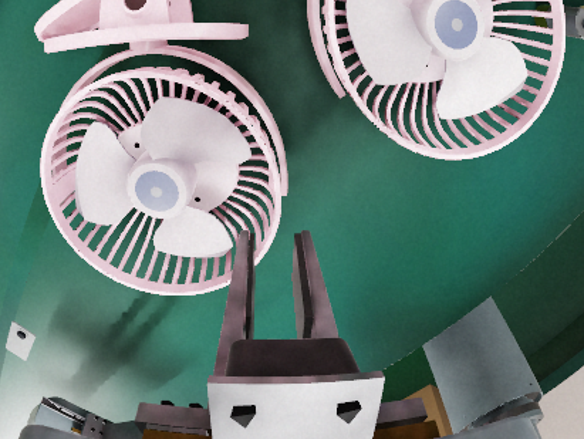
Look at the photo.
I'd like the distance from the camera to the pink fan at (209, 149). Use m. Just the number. 0.205
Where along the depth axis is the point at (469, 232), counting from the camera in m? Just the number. 0.309
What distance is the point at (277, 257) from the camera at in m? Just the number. 0.309
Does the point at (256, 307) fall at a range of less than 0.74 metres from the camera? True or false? true
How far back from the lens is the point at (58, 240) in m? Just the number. 0.286
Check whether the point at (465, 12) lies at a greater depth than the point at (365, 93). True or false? false
